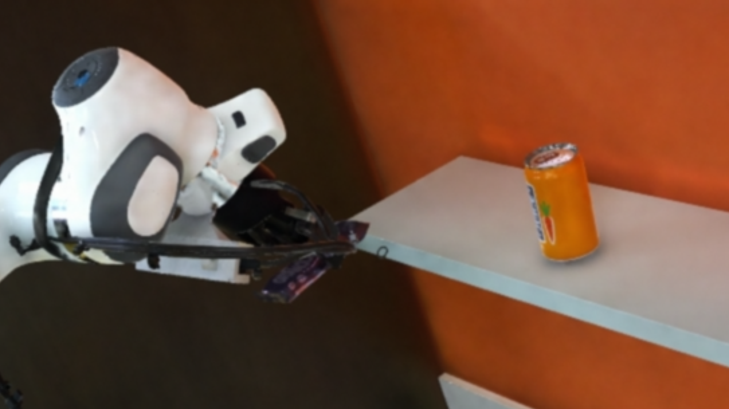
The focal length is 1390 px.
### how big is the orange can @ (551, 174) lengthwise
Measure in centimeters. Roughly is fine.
12 cm.

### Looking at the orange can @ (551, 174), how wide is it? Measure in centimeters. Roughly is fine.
6 cm.

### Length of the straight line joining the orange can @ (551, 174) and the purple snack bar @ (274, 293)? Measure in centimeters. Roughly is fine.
30 cm.

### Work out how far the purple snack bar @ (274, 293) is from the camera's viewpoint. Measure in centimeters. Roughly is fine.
138 cm.

